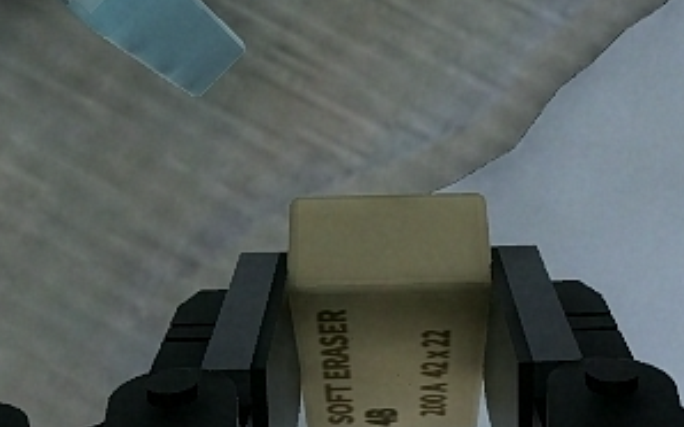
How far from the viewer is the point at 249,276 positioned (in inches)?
5.69

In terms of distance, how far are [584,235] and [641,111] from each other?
3.4 centimetres

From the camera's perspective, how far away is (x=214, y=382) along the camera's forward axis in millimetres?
116

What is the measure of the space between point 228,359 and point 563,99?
0.183m

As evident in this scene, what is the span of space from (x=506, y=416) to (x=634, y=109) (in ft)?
0.561

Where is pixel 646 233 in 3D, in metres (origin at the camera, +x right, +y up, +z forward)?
(0.075, -0.005, 0.289)

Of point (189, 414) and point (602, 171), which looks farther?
point (602, 171)

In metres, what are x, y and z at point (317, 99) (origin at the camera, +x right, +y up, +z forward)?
(-0.006, 0.028, 0.293)

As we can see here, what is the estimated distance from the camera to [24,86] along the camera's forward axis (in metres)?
0.294

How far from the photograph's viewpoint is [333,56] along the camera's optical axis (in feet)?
0.958

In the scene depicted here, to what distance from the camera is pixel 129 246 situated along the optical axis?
0.295 metres

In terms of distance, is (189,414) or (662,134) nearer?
(189,414)

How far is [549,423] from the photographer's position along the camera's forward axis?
0.346 ft

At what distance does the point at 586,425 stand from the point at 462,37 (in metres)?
0.197

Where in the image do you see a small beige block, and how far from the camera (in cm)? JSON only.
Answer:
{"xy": [368, 292], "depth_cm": 14.4}

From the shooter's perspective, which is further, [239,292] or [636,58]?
[636,58]

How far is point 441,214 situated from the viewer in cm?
14.9

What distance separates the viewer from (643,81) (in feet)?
0.942
